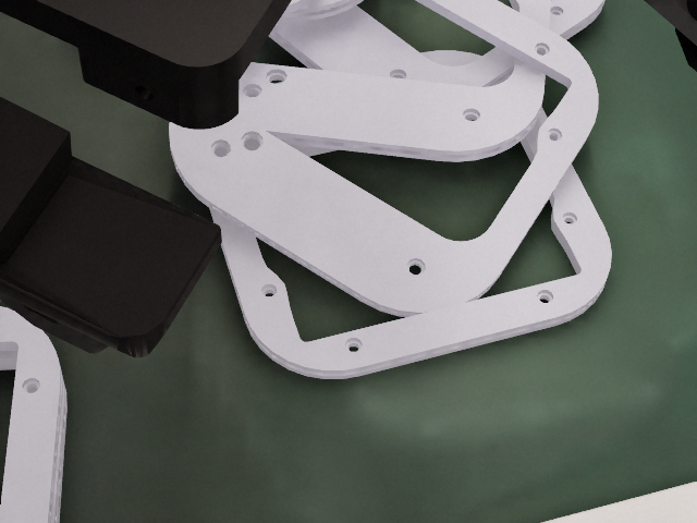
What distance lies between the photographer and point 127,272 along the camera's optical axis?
6.61 inches

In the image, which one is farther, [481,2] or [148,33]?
[481,2]

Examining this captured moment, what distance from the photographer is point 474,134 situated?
1.042 ft

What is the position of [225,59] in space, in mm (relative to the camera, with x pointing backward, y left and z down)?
(-149, 14, -23)

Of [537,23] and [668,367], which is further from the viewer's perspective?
[537,23]

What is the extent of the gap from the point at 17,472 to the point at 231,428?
4.6cm

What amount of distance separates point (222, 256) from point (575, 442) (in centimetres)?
9.2

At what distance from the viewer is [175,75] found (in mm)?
150

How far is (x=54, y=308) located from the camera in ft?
0.54

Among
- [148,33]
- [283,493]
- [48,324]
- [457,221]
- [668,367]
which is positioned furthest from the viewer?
[457,221]

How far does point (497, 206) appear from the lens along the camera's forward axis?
0.32 meters

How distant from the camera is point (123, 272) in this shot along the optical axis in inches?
6.60

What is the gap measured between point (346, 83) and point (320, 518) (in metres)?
0.11

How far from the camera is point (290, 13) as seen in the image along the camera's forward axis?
1.111 ft

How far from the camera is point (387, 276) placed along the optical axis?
303 mm

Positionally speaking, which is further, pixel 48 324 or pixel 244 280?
pixel 244 280

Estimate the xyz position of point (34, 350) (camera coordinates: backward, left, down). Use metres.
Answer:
(-0.282, 0.067, 0.019)

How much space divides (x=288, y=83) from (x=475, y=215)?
2.23 inches

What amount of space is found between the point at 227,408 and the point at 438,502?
0.05 m

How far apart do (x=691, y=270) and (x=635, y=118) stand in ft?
0.16

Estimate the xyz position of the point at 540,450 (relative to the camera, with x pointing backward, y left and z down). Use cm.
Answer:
(-28.5, -4.1, 4.1)

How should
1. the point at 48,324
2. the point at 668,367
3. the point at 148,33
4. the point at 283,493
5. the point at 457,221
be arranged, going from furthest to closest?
the point at 457,221 > the point at 668,367 > the point at 283,493 > the point at 48,324 > the point at 148,33

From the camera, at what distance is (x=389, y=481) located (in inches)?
11.01
